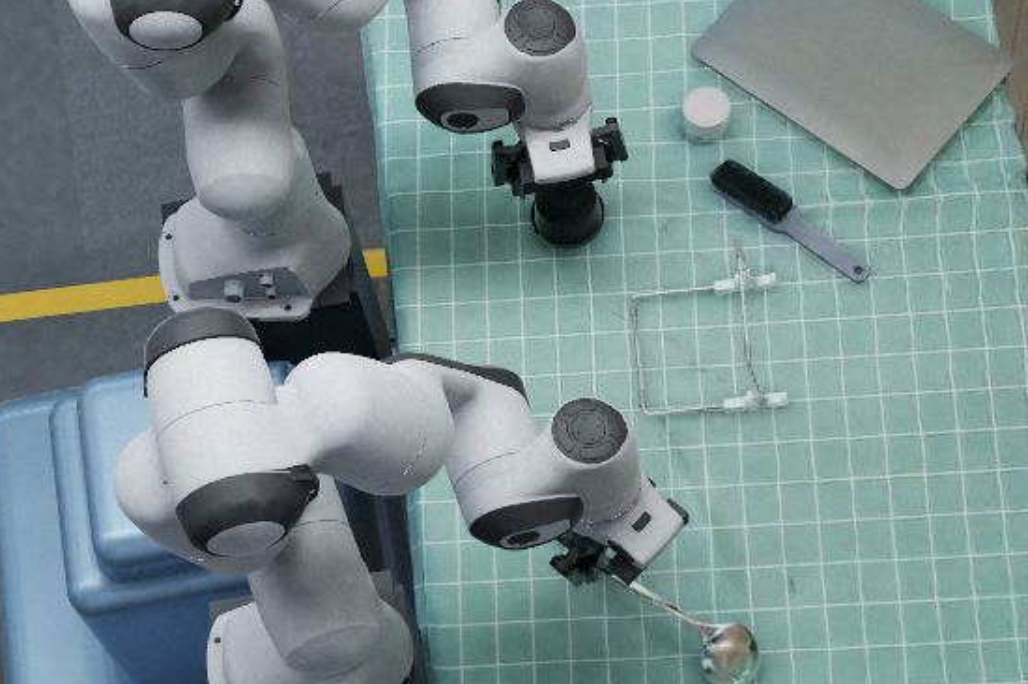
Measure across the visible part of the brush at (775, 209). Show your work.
True size ~ 21.0 cm
Endpoints: (716, 170), (870, 273)
Size in pixels = sqrt((870 - 716)**2 + (273 - 170)**2) = 185 px
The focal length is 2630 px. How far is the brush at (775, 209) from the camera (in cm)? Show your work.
Depth = focal length * true size / size in pixels = 2630 * 21.0 / 185 = 298.5 cm
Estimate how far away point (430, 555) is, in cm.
287.3
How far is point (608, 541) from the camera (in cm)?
256.9
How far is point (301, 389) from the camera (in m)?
2.225
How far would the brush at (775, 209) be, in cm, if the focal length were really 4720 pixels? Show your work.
Depth = focal length * true size / size in pixels = 4720 * 21.0 / 185 = 535.8 cm
